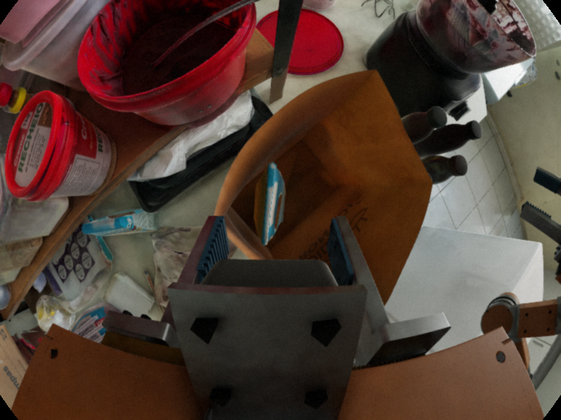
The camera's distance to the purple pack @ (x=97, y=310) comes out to 35.6 cm.
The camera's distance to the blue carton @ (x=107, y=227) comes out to 27.5 cm.
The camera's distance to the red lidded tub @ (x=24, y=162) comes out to 14.2 cm.
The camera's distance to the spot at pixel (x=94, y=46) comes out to 15.9 cm.
